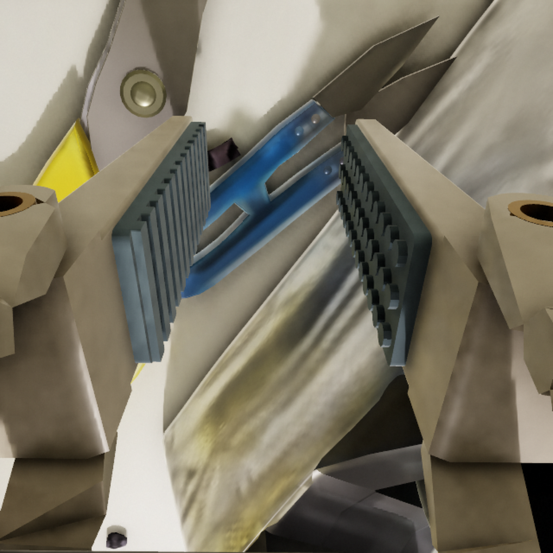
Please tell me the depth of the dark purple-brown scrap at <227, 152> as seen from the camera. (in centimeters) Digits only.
12.0

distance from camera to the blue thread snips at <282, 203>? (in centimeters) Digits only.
12.7

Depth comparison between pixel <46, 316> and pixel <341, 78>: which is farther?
pixel <341, 78>

